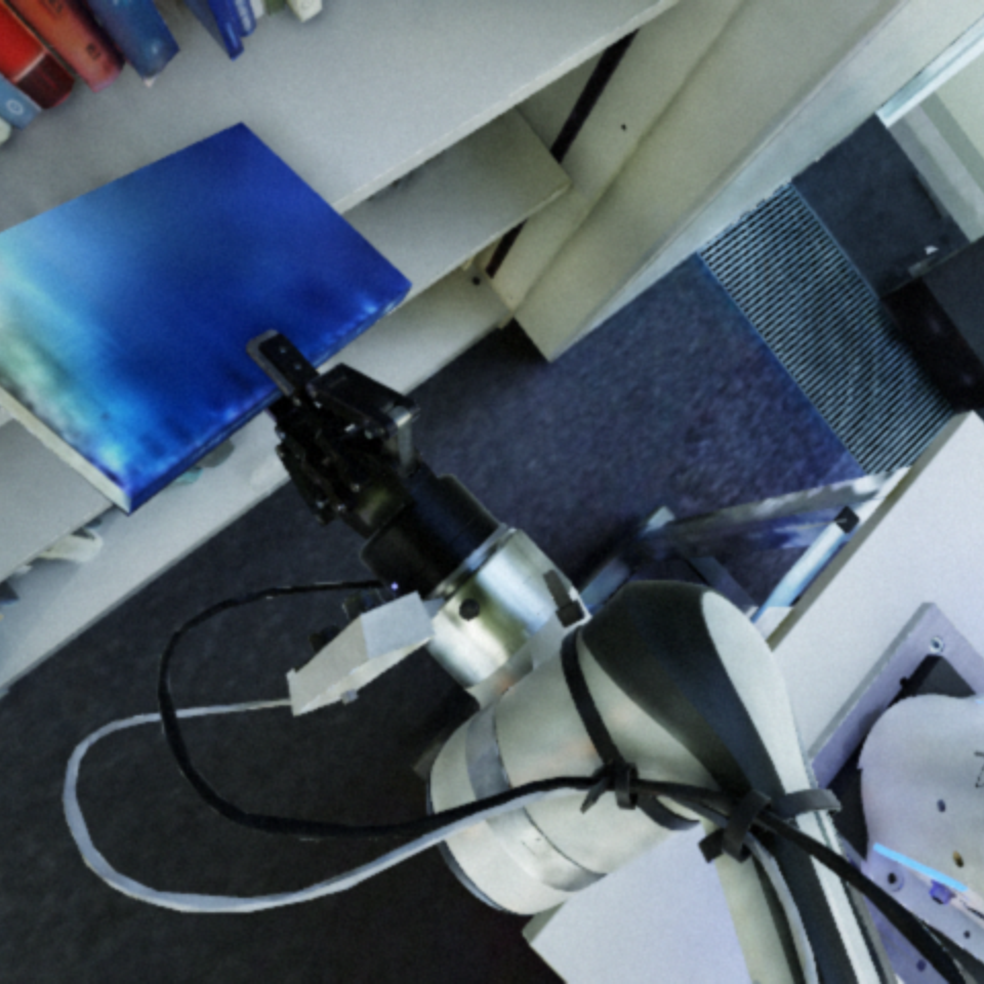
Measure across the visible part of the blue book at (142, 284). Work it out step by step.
Real span ≈ 15.5 cm
Opposite edges: (76, 199), (249, 421)
Span in pixels = √((249 − 76)² + (421 − 199)²) = 281 px
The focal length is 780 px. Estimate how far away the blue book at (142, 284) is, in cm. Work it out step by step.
Depth = focal length × real span ÷ span in pixels = 780 × 15.5 ÷ 281 = 43.0 cm
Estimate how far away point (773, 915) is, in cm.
26.4
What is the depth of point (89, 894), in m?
1.118
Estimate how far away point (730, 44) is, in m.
0.731
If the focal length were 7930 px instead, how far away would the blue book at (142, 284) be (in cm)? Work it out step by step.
Depth = focal length × real span ÷ span in pixels = 7930 × 15.5 ÷ 281 = 437.4 cm
